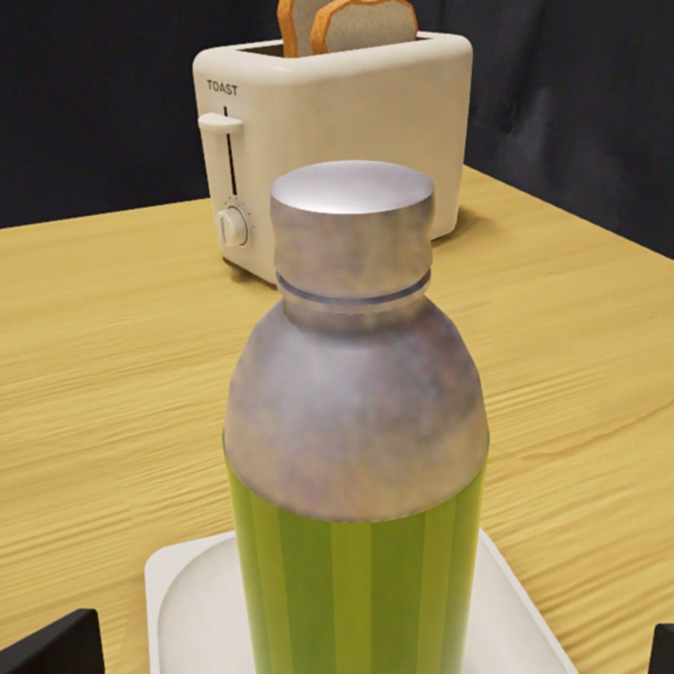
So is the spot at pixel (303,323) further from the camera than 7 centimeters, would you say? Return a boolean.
true
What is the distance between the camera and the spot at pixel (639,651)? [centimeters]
24.0 centimeters
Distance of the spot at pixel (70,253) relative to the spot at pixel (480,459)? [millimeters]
516 millimeters
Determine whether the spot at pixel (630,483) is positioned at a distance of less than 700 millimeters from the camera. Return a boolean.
true
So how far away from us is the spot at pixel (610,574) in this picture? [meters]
0.270 meters
